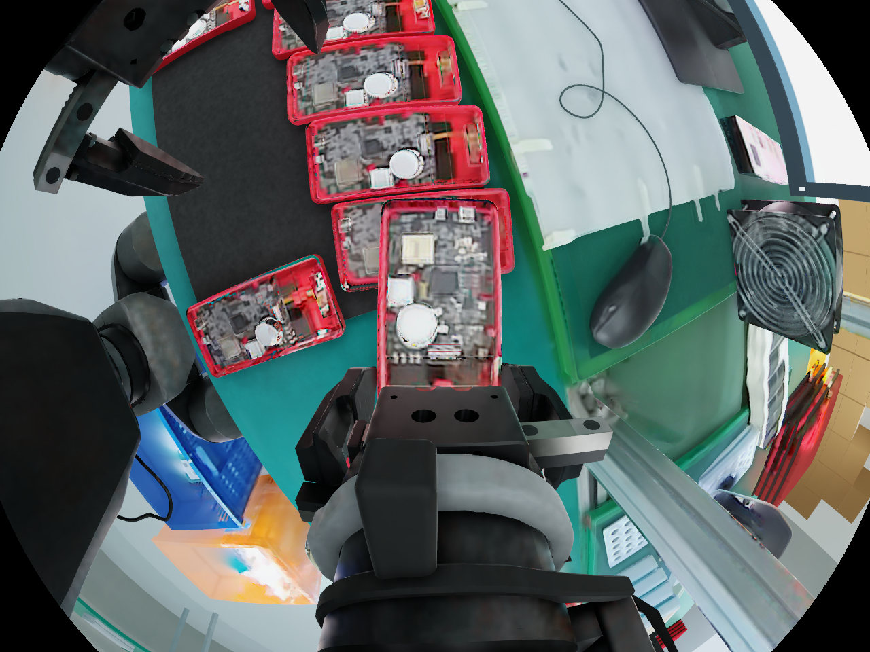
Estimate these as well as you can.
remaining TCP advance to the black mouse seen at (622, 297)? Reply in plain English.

The approach-axis offset between the TCP and the black mouse seen at (622, 297) is 6.2 cm.

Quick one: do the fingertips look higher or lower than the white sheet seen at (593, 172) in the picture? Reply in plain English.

In the picture, the fingertips appear lower than the white sheet seen at (593, 172).

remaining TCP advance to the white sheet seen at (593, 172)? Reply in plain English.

The approach-axis offset between the TCP and the white sheet seen at (593, 172) is 8.3 cm.

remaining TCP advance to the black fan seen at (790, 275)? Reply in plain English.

The approach-axis offset between the TCP and the black fan seen at (790, 275) is 2.8 cm.

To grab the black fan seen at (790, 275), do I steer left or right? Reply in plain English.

Relative to the gripper, the black fan seen at (790, 275) is on the right.

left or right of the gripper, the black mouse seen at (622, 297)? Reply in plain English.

To bring the tool in line with the black mouse seen at (622, 297), nudge it right.

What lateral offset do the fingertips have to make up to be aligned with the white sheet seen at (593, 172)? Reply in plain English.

Lining my fingers up with the white sheet seen at (593, 172) takes a sideways move of 12.2 cm right.

